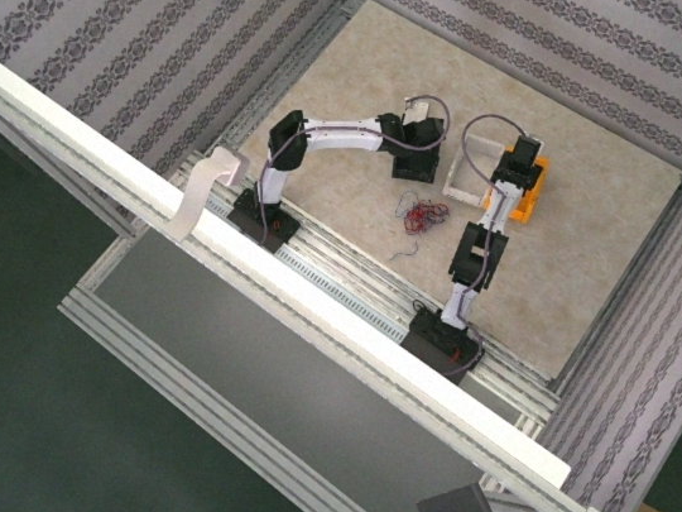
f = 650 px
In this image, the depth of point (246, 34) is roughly 6.0 ft.
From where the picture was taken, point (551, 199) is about 5.9 ft away.
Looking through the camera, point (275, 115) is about 6.4 ft away.
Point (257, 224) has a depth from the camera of 6.0 ft.
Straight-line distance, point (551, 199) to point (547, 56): 1.3 ft.
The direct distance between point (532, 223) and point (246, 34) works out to 3.2 ft.
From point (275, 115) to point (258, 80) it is 0.5 ft.
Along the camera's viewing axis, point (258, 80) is 6.6 ft out.
